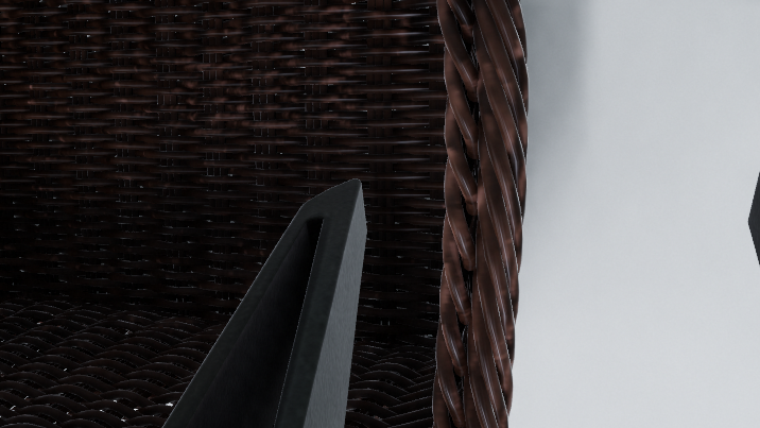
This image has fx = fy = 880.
<question>how far do the fingers have to go forward to get to the spot at pixel (244, 135)
Give it in cm.</question>
<answer>15.4 cm</answer>
<question>What is the depth gap between the gripper fingertips and the spot at pixel (91, 75), along the approach direction only? Give it in cm.</question>
<answer>18.5 cm</answer>
<question>Sideways move to line up with the spot at pixel (244, 135), please. Give it in cm.</question>
<answer>left 8.7 cm</answer>
